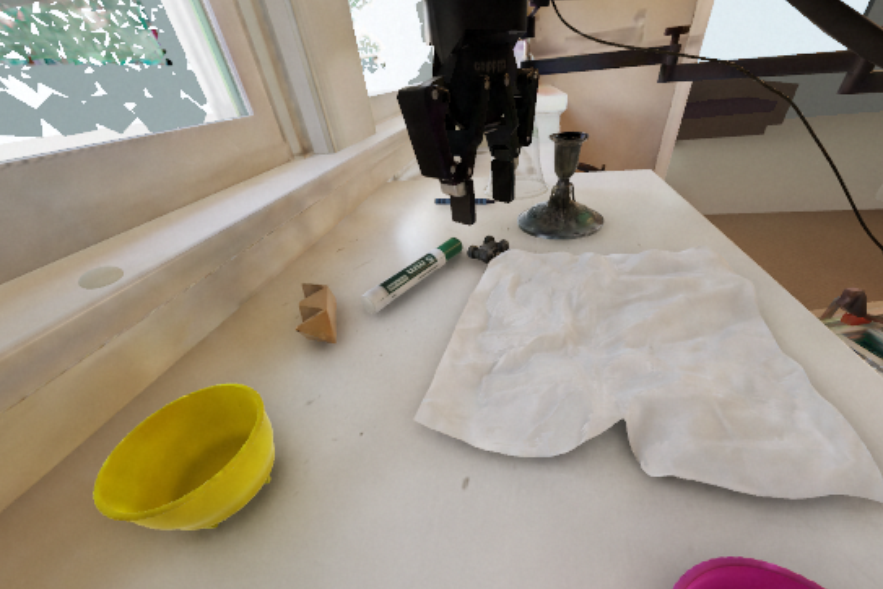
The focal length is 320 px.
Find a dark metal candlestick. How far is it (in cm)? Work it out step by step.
Location: (555, 223)
Edge pixels: (561, 132), (561, 239)
Apparent span = 239 − 132 = 107 px
Actual span ≈ 10.9 cm
Depth = focal length × actual span ÷ apparent span = 320 × 10.9 ÷ 107 = 32.6 cm
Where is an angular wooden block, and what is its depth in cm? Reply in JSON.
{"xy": [317, 296], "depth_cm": 24.9}
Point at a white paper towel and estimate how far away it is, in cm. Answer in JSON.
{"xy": [524, 396], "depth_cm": 17.4}
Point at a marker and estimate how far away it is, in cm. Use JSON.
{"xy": [400, 280], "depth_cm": 27.0}
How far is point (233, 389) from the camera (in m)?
0.160
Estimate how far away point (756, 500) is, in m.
0.134
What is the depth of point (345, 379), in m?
0.207
